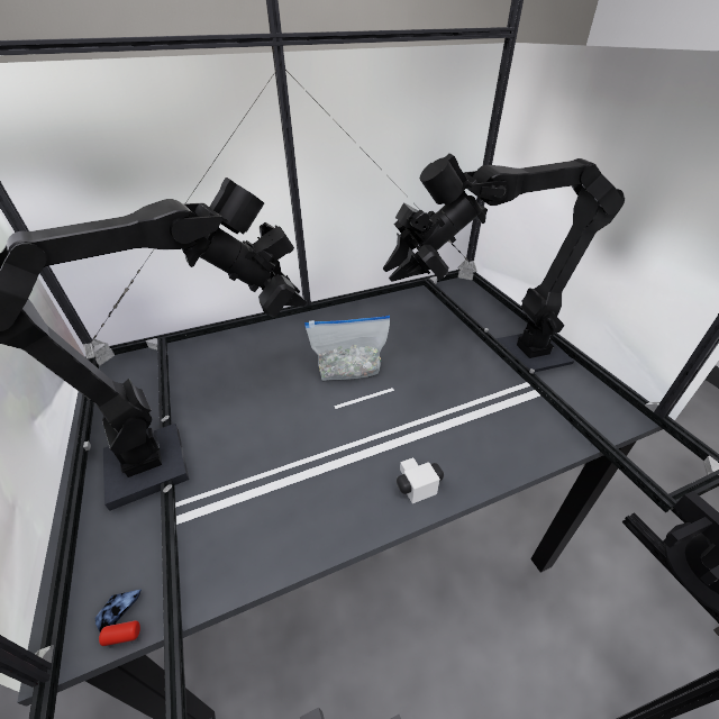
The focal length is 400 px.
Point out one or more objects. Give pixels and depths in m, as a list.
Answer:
- clear resealable bag (349, 340): 0.934 m
- red rounded block (116, 630): 0.564 m

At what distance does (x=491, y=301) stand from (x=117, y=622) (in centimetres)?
116.5

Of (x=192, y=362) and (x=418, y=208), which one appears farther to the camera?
(x=418, y=208)

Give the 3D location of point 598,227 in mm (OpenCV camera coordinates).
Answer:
(490, -271, 824)

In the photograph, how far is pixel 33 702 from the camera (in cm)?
50.8

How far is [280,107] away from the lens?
0.892 m

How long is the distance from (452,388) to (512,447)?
0.200 meters

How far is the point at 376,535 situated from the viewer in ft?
2.259

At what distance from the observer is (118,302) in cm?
99.8

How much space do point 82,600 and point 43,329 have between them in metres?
0.417

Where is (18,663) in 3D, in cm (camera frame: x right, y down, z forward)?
(-40.8, 36.4, 48.0)

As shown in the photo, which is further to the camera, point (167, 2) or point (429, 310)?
point (167, 2)

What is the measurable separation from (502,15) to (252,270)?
2.154 metres

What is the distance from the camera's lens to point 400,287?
1.304 metres

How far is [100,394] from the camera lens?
0.646 m

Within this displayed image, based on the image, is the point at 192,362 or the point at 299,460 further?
the point at 192,362

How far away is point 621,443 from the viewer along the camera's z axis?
83.2cm

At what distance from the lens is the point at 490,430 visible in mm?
860
